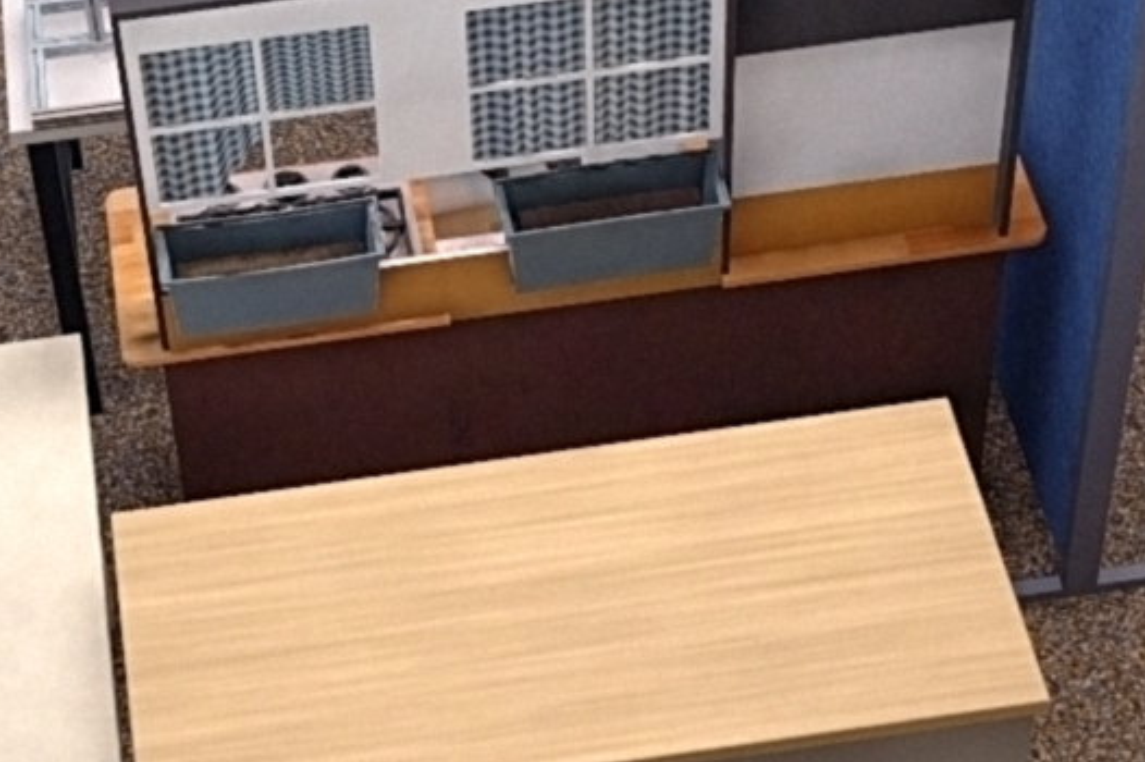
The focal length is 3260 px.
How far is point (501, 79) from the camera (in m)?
3.582
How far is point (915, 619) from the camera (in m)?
3.392
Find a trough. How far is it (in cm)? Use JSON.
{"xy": [588, 260], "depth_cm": 373.7}
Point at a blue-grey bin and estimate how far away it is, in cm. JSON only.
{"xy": [197, 238], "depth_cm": 373.2}
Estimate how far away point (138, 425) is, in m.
4.435
